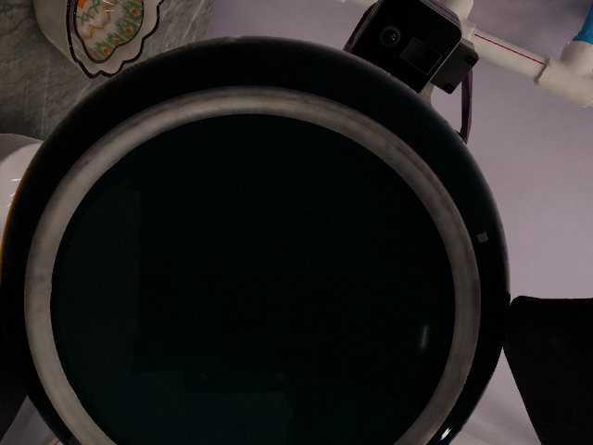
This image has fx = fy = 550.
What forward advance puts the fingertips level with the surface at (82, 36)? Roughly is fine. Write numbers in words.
forty-one centimetres
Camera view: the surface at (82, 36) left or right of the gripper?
left
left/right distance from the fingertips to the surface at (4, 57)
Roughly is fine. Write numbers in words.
twenty-three centimetres left
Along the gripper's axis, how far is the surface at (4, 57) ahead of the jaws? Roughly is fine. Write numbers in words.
thirty-six centimetres
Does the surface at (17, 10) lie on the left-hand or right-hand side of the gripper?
left
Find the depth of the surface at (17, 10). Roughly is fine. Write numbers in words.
forty-two centimetres
